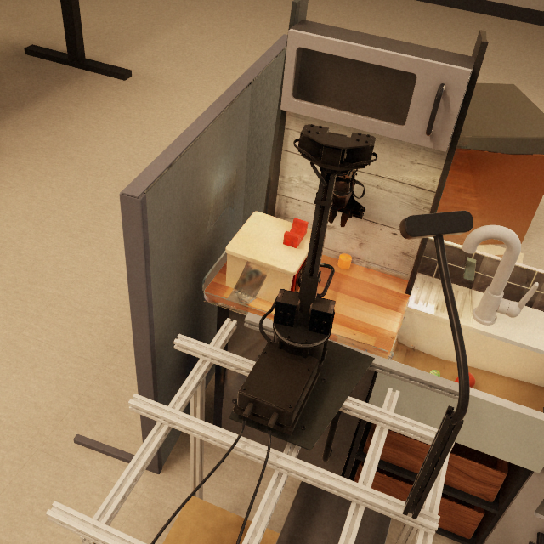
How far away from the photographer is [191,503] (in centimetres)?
126.4

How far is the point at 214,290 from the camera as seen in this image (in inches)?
48.89

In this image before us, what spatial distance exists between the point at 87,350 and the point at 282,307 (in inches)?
40.61

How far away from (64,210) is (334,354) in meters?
1.58

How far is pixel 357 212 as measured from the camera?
119.5 centimetres

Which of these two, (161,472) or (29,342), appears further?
(29,342)

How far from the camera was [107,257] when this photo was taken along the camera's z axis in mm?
2109

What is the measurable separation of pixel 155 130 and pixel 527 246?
172.3 cm

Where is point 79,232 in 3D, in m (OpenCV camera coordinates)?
(-0.705, -0.145, 2.201)

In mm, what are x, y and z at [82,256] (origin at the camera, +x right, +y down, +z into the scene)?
(-664, -55, 2101)

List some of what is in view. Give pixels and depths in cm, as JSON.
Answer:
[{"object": "tap spout", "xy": [497, 234], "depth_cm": 110.7}, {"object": "microwave door", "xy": [416, 93], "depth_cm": 102.6}, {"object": "red arch block", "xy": [300, 227], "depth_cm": 122.4}]

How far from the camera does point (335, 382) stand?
3.299 ft

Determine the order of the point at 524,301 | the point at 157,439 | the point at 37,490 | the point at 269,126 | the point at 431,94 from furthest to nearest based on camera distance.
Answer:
1. the point at 269,126
2. the point at 37,490
3. the point at 524,301
4. the point at 431,94
5. the point at 157,439

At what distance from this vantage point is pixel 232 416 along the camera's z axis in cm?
93.6

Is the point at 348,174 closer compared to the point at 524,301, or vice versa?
the point at 348,174

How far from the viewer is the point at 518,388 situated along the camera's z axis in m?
1.24

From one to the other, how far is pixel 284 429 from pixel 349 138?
1.423ft

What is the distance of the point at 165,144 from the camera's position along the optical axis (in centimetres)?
273.9
